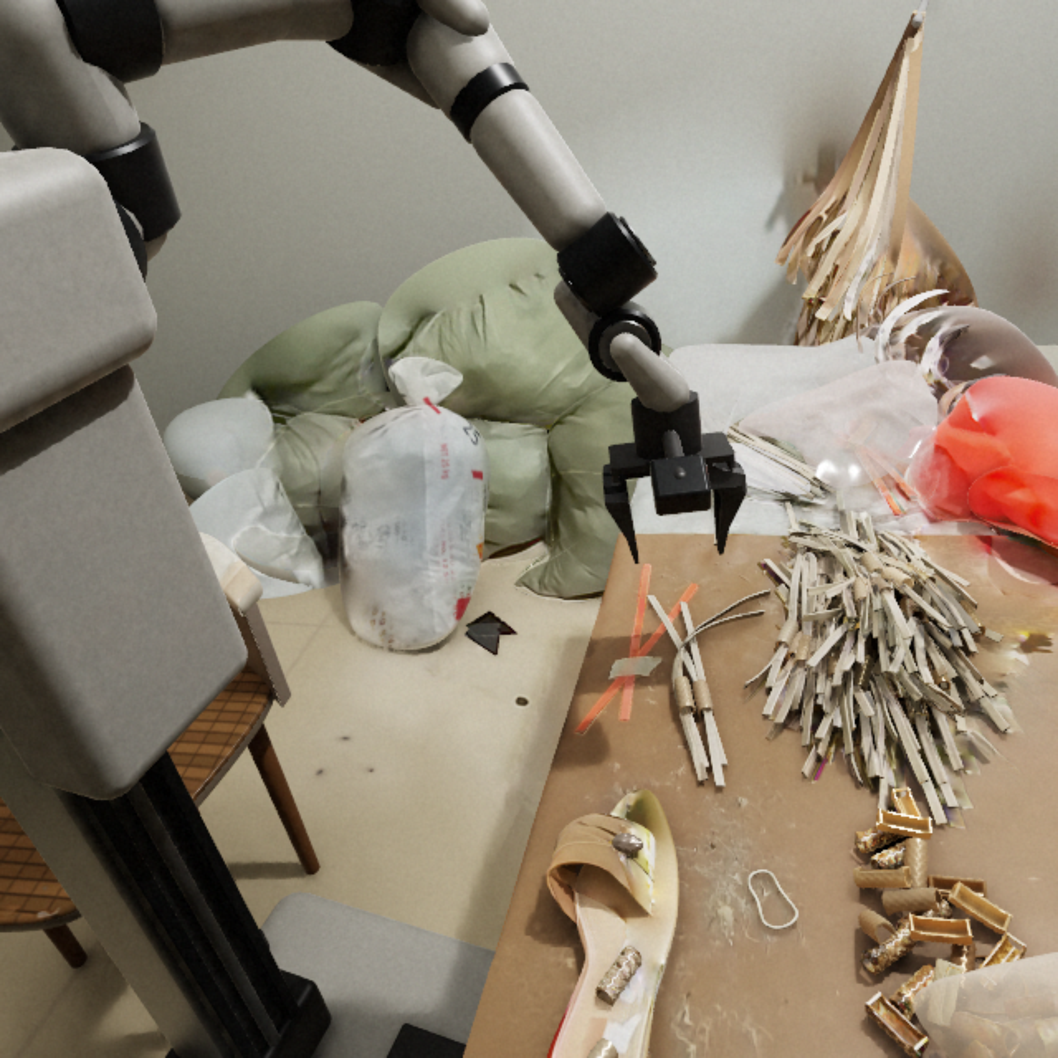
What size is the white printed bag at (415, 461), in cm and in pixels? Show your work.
Actual size ≈ 69.2 cm
Edges: (408, 649), (420, 357)
Size in the image = √((420 - 408)² + (649 - 357)²) = 292 px
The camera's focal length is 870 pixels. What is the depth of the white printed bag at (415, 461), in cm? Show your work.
Depth = focal length · actual size / size in the image = 870 · 69.2 / 292 = 206.2 cm
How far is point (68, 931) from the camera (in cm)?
141.5
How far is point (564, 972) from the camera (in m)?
0.579
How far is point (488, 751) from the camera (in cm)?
172.5
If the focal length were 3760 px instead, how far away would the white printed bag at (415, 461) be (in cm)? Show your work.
Depth = focal length · actual size / size in the image = 3760 · 69.2 / 292 = 891.1 cm
